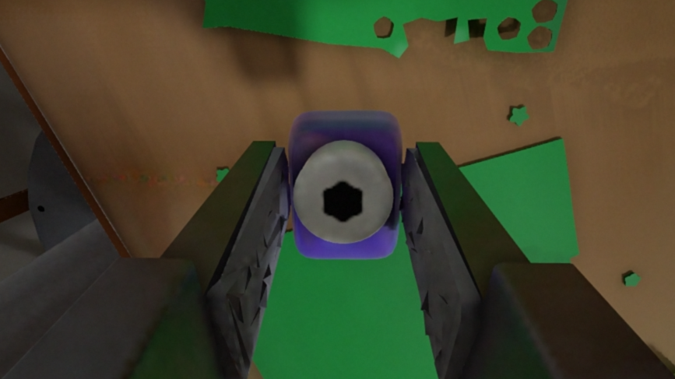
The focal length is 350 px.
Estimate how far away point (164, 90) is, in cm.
13.4
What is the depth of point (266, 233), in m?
0.052
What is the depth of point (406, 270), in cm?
15.6
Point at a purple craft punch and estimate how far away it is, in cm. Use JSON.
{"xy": [349, 172], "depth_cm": 5.2}
